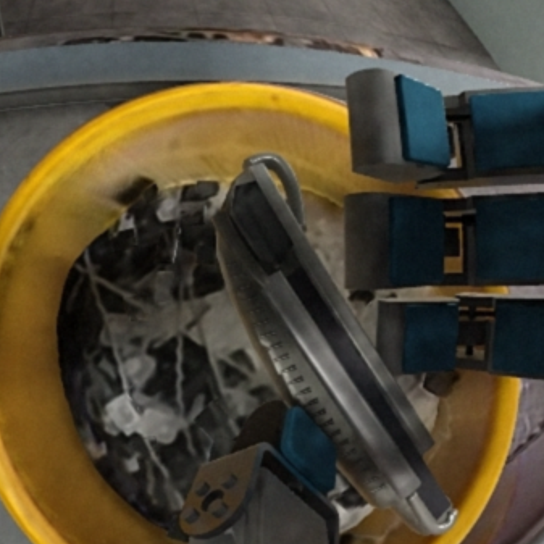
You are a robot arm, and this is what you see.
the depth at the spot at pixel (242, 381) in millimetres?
162 millimeters
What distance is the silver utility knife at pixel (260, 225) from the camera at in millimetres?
127 millimeters
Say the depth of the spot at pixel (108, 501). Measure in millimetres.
136 millimeters
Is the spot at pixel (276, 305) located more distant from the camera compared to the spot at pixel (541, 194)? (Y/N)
Y
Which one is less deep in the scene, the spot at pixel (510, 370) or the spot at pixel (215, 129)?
the spot at pixel (510, 370)
